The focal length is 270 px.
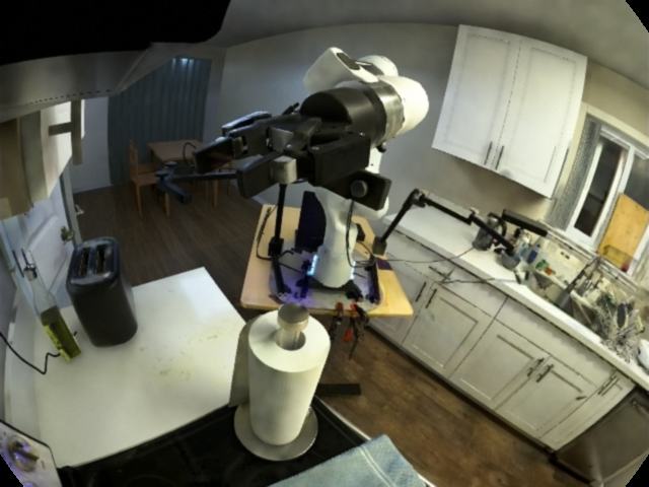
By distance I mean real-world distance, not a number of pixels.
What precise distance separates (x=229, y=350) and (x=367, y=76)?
2.062 feet

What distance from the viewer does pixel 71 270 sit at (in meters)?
0.419

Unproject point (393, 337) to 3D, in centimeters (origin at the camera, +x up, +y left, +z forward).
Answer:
(-66.8, -49.5, 177.6)

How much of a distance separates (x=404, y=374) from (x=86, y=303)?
5.955ft

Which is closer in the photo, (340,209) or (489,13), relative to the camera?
(340,209)

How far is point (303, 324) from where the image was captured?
11.15 inches

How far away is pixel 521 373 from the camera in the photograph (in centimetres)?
112.3

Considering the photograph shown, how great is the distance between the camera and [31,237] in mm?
507

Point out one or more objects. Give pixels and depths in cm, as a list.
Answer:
- black toaster (104,281): 43.2 cm
- paper towel roll (266,376): 28.2 cm

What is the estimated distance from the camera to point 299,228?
46.13 inches

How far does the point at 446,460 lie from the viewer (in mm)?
1075

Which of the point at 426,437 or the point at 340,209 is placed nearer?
the point at 340,209

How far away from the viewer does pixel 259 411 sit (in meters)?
0.341

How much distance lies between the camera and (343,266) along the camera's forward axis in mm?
947

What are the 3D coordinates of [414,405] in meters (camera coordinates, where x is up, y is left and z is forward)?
(-1.038, -0.576, 1.427)

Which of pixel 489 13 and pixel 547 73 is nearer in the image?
pixel 547 73

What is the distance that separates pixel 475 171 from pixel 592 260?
3.430ft

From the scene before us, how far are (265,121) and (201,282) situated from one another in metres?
0.700
